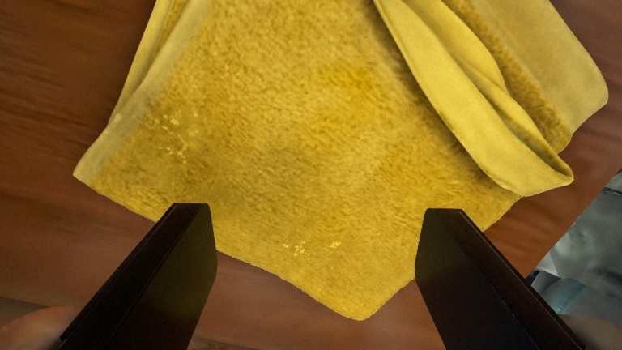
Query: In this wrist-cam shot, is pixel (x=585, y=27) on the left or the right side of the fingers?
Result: Right.
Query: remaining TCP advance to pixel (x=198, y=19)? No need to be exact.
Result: Roughly 7 cm.
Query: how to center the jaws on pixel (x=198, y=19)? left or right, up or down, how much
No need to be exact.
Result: Needs 5 cm left and 5 cm up to point at pixel (x=198, y=19).
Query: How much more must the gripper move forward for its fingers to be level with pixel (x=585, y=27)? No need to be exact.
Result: About 8 cm, forward only.
